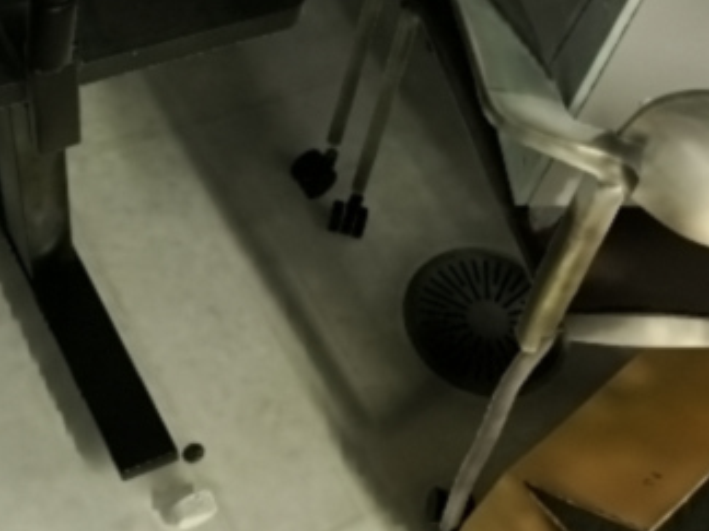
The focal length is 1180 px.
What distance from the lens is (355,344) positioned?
4.925ft

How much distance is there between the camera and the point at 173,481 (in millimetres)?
1362

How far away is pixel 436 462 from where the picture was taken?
4.716ft

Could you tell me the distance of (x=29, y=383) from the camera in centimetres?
139.2

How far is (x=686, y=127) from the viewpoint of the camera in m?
0.865

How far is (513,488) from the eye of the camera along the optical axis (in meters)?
1.117

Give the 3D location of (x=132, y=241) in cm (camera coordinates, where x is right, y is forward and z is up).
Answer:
(-28.2, 151.7, 3.0)

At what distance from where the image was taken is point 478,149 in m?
1.156

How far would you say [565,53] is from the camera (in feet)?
3.020

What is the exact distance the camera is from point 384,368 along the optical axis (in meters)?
1.491
